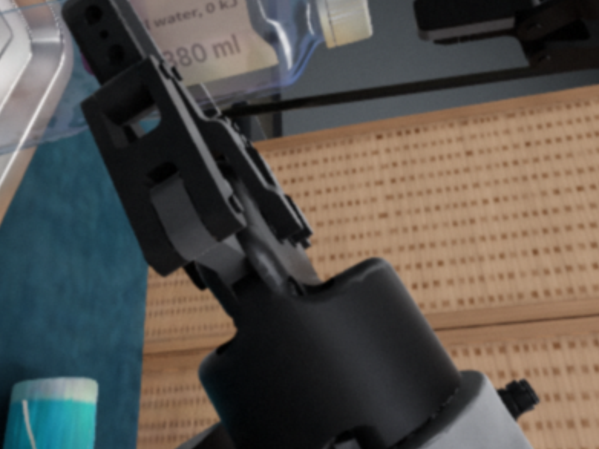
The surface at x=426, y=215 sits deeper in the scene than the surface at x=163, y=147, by 100.4 centimetres.
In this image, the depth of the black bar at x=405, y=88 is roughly 101.4 centimetres.
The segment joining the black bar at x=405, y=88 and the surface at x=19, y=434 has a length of 84.9 centimetres.
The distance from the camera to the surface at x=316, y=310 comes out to 16.8 centimetres.
